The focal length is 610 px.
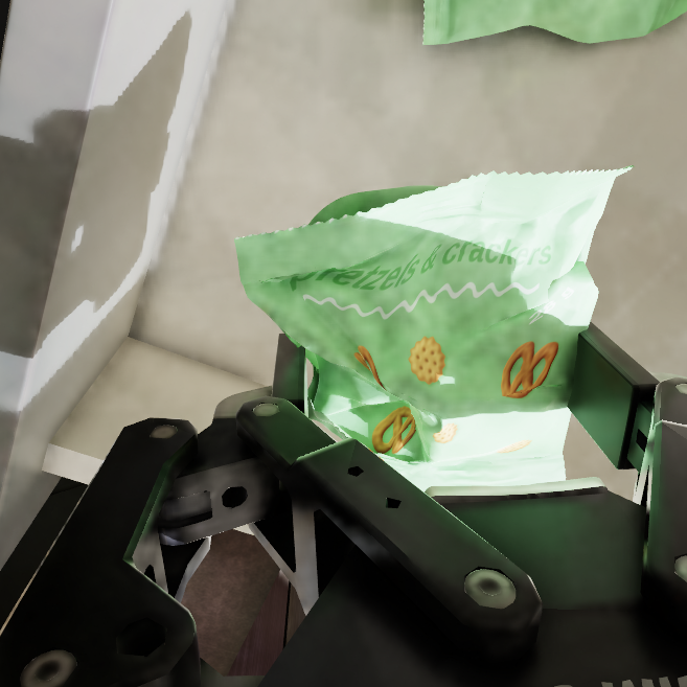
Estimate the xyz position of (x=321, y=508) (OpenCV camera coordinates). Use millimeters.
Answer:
(-3, 25, 91)

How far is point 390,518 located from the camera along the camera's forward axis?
0.082 metres

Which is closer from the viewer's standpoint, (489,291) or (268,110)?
(489,291)

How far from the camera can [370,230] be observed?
125 millimetres

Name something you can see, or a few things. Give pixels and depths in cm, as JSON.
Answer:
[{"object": "green snack packet", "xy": [372, 285], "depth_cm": 13.4}]

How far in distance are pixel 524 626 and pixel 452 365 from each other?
0.079 meters

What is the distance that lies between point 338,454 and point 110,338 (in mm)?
174

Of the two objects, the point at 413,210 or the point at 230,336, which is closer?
the point at 413,210

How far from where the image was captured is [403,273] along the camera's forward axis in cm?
13.4

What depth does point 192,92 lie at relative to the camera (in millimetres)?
224

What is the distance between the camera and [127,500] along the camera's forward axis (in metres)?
0.093

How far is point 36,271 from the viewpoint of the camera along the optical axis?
14.3cm

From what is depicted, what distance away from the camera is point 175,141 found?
0.739 feet

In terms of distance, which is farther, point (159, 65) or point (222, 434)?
point (159, 65)

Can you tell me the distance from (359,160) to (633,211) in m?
0.119

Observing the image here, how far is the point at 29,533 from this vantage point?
544mm

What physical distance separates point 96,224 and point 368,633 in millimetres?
133

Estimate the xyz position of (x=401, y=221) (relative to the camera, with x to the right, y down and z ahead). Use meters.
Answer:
(0.012, -0.026, 0.128)
